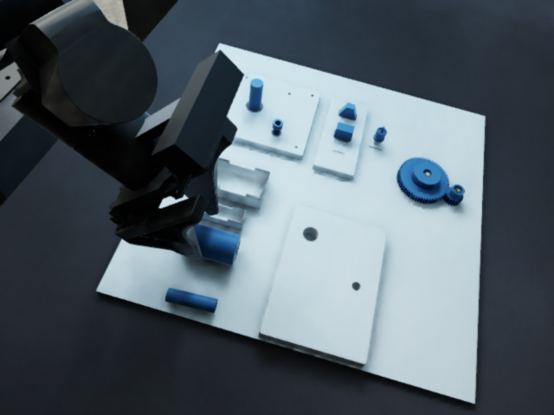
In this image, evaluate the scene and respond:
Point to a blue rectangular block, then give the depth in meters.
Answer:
(344, 129), 0.567 meters

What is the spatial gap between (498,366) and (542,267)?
139 mm

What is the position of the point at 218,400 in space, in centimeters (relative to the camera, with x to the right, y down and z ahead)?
(-5.4, 17.8, 42.7)

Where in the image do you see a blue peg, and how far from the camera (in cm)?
[254, 92], 56.0 cm

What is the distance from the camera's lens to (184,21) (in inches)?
26.75

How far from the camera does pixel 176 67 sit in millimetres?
632

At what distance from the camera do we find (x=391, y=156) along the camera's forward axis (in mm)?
587

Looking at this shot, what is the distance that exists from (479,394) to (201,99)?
38.6cm

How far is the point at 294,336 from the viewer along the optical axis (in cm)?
44.4

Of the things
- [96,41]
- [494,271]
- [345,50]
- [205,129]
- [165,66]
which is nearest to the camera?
[96,41]

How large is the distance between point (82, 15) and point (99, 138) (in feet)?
0.319

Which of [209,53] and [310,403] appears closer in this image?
[310,403]

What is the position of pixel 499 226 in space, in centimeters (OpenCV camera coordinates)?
(26.7, 2.3, 55.9)

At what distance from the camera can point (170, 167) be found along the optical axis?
29.9 cm

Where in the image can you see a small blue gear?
(454, 201)

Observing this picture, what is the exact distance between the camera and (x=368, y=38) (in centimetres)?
70.6

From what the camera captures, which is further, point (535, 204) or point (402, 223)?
point (535, 204)

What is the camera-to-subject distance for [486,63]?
70.7cm

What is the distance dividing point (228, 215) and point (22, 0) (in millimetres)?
284

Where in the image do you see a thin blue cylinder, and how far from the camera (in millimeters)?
(201, 300), 451 millimeters

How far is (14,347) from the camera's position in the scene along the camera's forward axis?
16.94 inches
